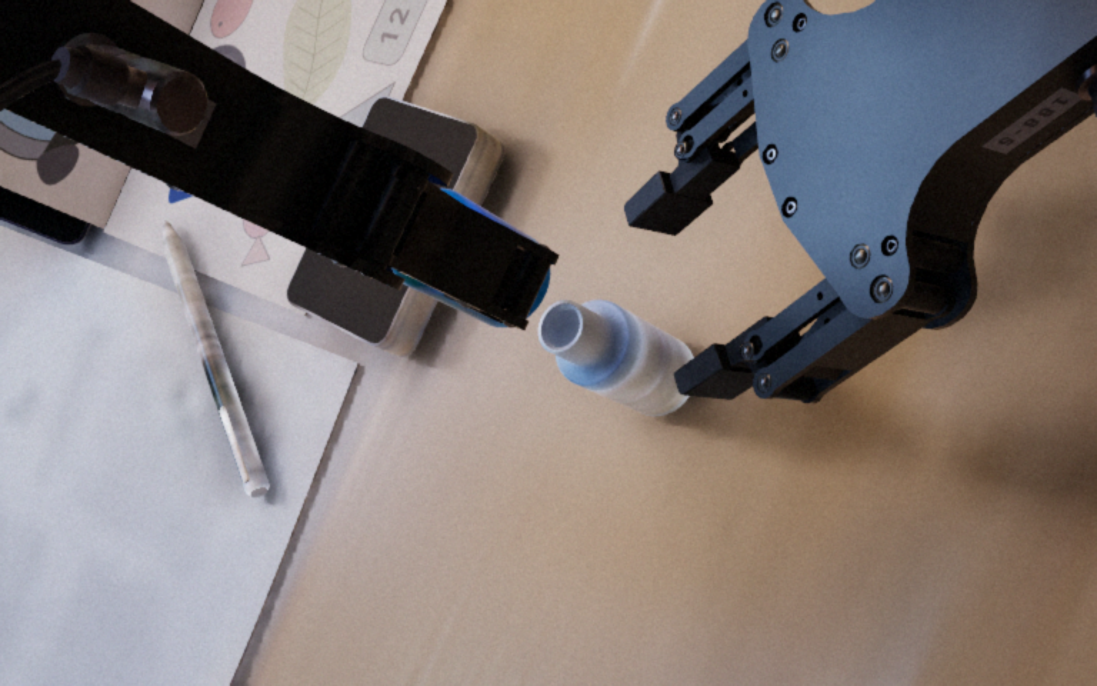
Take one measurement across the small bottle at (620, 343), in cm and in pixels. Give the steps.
True size ~ 2.6 cm
Endpoints: (598, 394), (633, 314)
Apparent size = sqrt((633 - 598)**2 + (394 - 314)**2) = 87 px
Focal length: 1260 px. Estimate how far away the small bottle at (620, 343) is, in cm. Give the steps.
Depth = focal length * true size / apparent size = 1260 * 2.6 / 87 = 37.7 cm
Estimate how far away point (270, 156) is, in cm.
23.5
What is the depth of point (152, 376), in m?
0.539
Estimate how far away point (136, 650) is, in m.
0.498
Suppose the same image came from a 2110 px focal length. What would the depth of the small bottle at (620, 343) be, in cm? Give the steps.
Depth = focal length * true size / apparent size = 2110 * 2.6 / 87 = 63.1 cm
